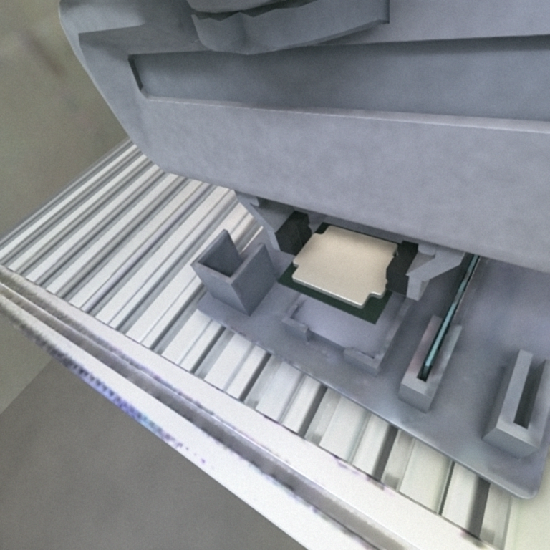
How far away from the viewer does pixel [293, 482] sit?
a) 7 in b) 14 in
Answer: a)
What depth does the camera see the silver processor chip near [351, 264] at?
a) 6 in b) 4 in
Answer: a)
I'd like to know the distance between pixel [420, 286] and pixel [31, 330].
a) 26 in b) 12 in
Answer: b)
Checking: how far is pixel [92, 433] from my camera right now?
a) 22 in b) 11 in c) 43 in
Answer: c)
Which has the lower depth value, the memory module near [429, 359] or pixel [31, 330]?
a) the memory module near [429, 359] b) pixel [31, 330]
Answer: a)
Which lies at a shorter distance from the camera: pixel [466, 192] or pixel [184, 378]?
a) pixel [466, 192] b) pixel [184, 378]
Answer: a)
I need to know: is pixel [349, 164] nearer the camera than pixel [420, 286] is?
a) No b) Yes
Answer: b)
